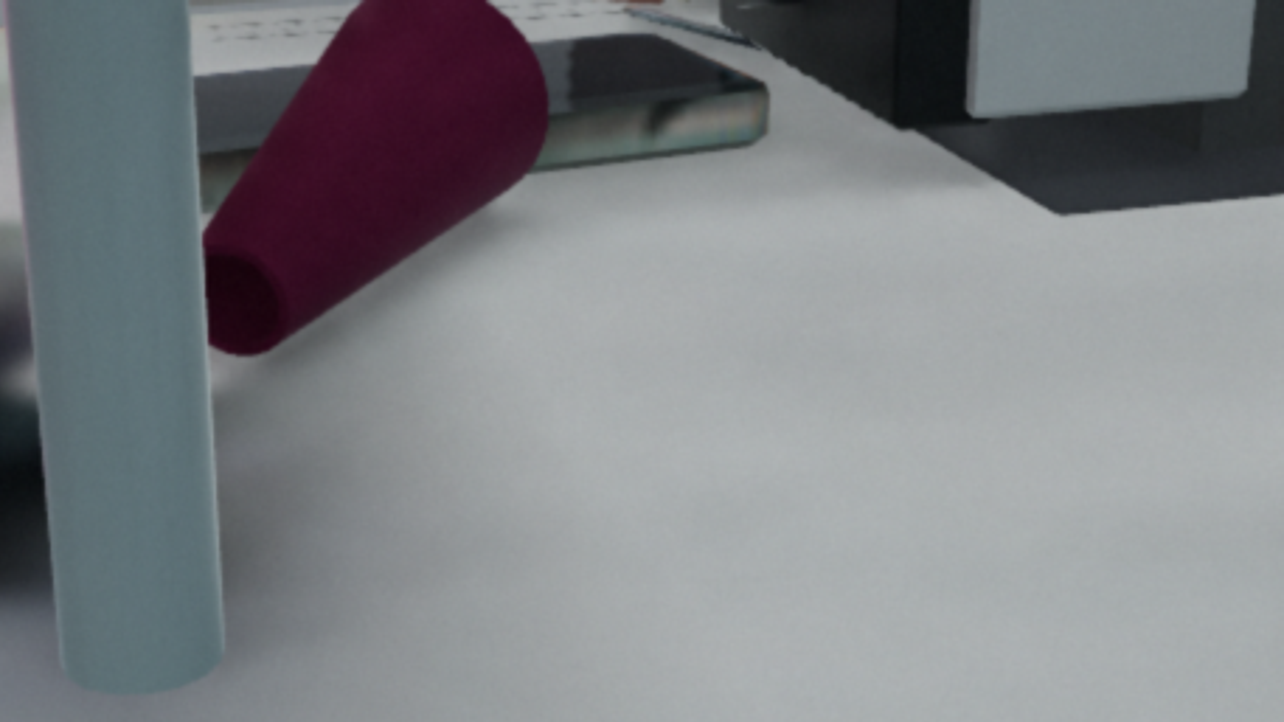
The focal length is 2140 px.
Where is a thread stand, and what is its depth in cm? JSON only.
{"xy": [82, 96], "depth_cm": 23.5}
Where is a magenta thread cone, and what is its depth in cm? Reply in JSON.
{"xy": [372, 172], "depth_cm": 39.3}
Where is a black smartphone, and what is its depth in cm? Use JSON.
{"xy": [678, 96], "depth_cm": 49.7}
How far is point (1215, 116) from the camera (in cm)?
48.7
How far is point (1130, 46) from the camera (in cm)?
46.6
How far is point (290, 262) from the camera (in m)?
0.370
